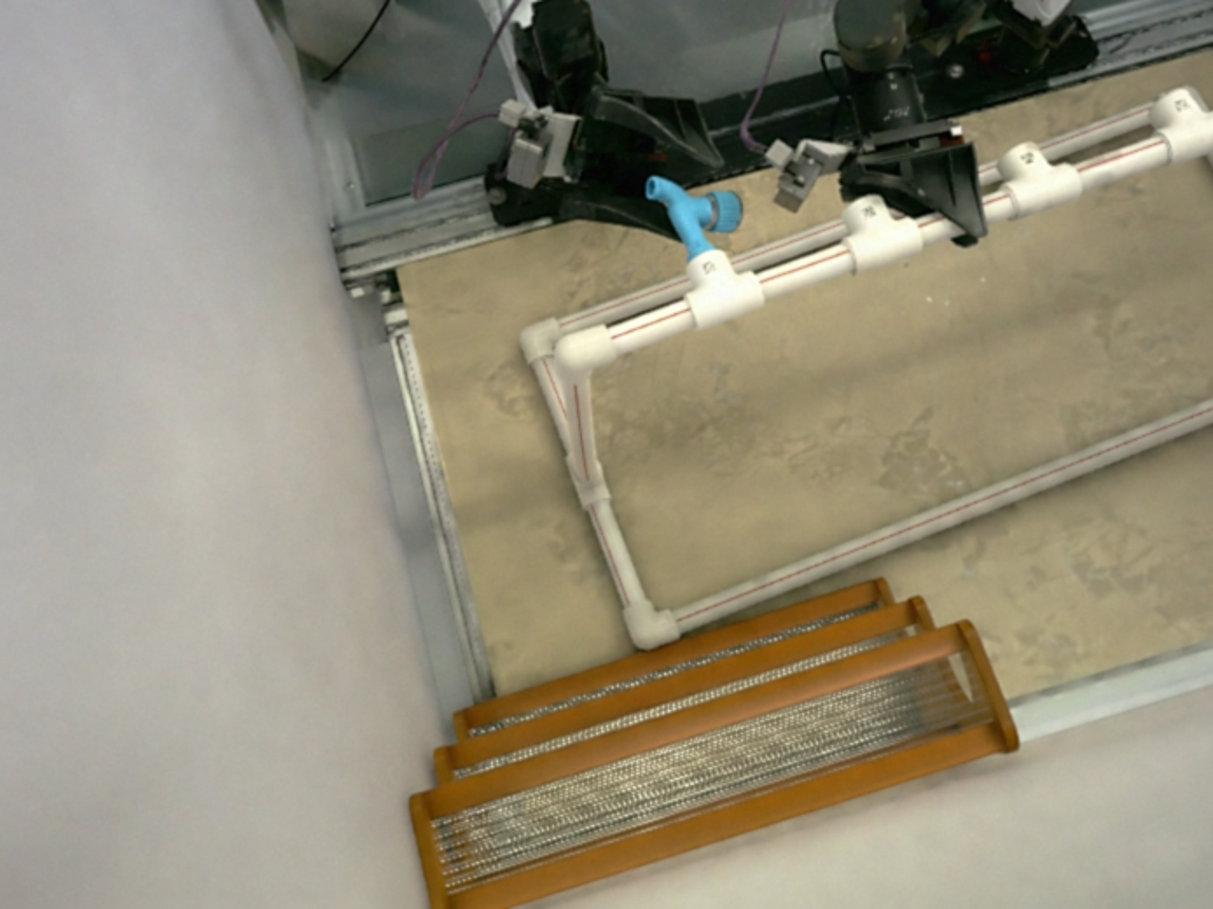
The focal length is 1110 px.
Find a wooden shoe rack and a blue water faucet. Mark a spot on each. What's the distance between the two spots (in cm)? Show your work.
Wooden shoe rack: pixel (607, 775), depth ≈ 93.2 cm
Blue water faucet: pixel (708, 208), depth ≈ 100.1 cm
Gap across the image ≈ 49.4 cm
Depth gap = 100.1 − 93.2 = 6.9 cm
Total distance = √(gap across the image² + depth gap²) = √(49.4² + 6.9²) = 49.9 cm
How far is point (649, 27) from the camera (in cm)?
150.2
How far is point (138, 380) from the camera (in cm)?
57.3
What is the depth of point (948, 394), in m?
1.318
